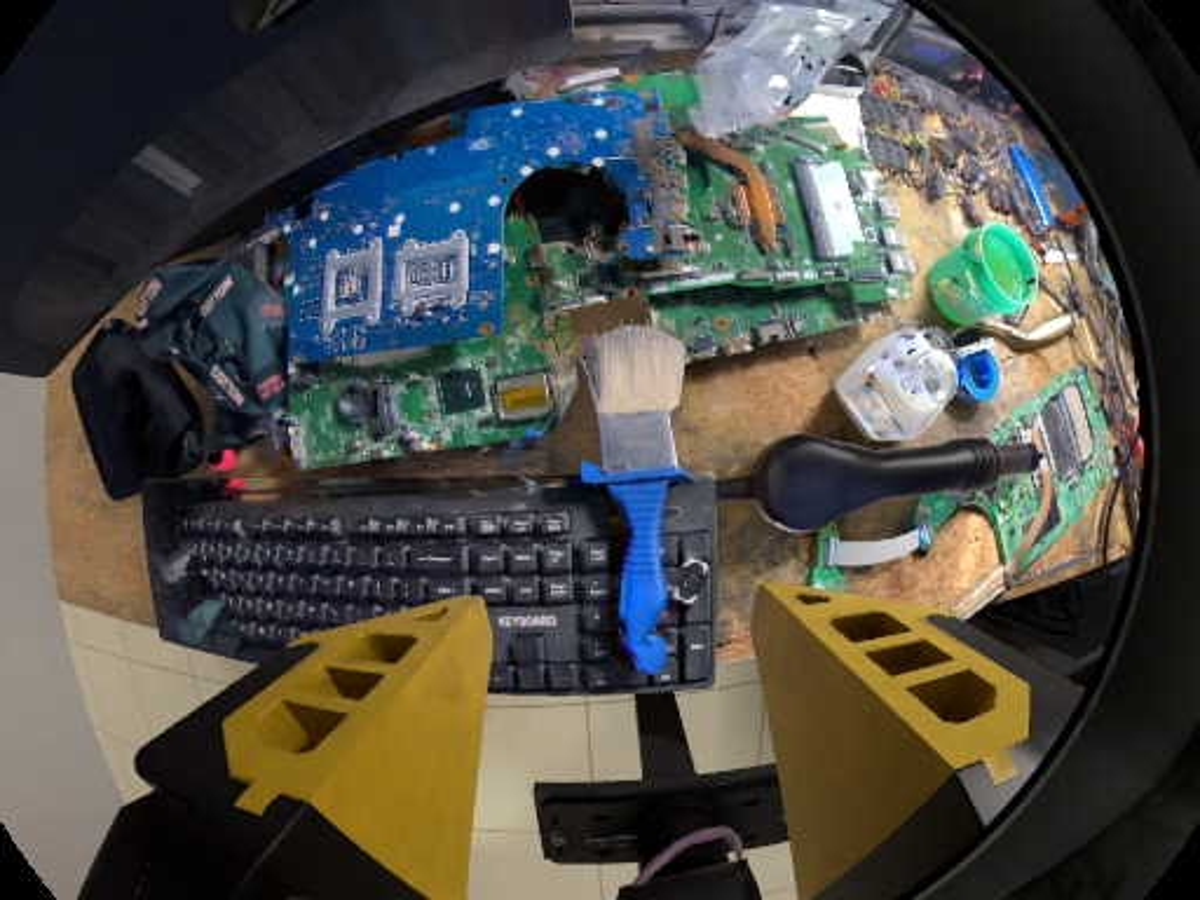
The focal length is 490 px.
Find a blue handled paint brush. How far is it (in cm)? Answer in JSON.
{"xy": [631, 458], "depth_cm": 26.5}
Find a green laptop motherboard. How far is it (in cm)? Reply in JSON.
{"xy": [1046, 512], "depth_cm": 28.2}
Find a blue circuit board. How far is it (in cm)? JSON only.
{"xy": [406, 251], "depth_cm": 26.1}
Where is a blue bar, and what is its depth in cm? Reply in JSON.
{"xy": [1016, 155], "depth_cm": 28.6}
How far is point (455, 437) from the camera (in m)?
0.286
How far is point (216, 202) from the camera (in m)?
0.205
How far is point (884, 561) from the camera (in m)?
0.280
